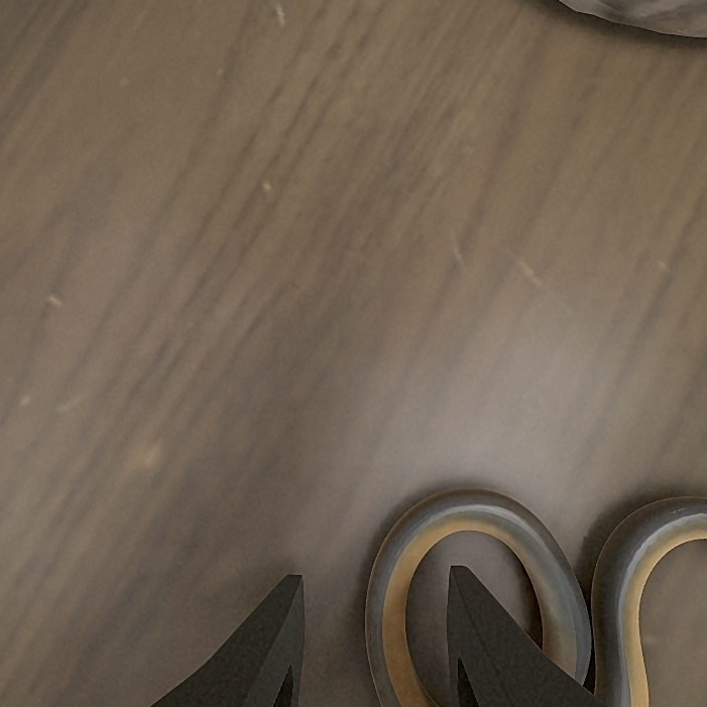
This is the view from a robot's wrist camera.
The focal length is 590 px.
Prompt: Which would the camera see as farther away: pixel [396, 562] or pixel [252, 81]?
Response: The farther one is pixel [252, 81].

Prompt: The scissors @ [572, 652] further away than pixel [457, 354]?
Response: no

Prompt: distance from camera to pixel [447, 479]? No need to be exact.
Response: It's roughly 5 in from the lens.

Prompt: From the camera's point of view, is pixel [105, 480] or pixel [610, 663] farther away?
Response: I'd go with pixel [105, 480].

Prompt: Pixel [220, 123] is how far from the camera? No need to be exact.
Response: 5 in, roughly.

